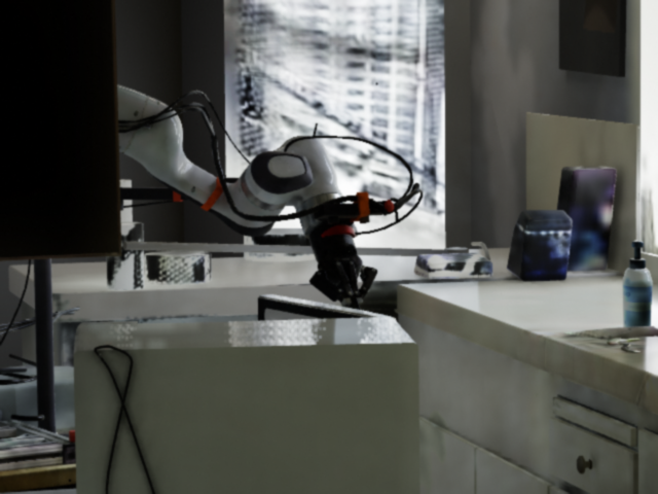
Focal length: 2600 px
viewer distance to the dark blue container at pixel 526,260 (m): 5.81
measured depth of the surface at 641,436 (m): 4.40
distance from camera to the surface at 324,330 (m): 4.16
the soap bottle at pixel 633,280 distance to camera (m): 4.88
